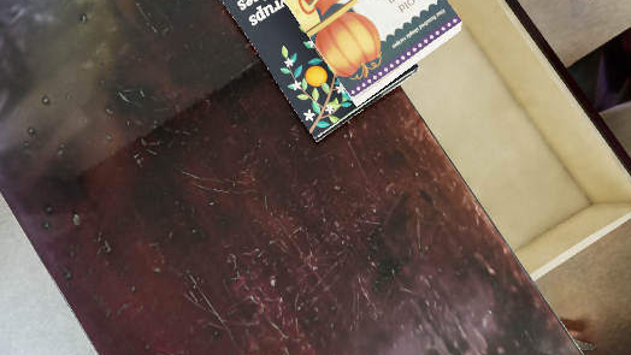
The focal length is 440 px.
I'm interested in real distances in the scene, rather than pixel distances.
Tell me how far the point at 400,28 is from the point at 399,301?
304mm

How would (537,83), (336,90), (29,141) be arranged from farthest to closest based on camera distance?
(537,83)
(29,141)
(336,90)

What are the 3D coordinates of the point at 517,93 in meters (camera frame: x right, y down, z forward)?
(0.360, -0.150, 0.805)

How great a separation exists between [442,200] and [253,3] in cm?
32.0

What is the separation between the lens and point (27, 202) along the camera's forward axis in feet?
1.788

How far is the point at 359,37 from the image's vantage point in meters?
0.457

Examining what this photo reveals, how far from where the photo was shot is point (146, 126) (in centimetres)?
54.6

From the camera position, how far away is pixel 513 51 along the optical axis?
0.739m

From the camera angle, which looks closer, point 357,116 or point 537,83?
point 357,116

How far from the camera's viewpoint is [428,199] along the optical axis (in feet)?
1.732

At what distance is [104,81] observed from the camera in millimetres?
552

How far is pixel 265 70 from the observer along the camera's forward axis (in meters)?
0.546

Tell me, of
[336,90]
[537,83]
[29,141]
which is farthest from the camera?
[537,83]

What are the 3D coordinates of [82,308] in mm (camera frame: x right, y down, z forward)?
(-284, 160, 533)

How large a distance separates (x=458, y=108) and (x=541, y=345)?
44.6 centimetres

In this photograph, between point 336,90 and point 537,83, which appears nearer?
point 336,90

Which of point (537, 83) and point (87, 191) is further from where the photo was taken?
point (537, 83)

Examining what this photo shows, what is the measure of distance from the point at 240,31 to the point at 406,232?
12.48 inches

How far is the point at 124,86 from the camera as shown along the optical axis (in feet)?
1.808

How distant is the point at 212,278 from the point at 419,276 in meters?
0.247

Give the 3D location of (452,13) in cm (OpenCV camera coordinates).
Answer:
(13.4, -16.1, 44.4)

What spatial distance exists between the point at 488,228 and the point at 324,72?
26.3 cm

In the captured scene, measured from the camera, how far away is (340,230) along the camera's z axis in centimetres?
52.9
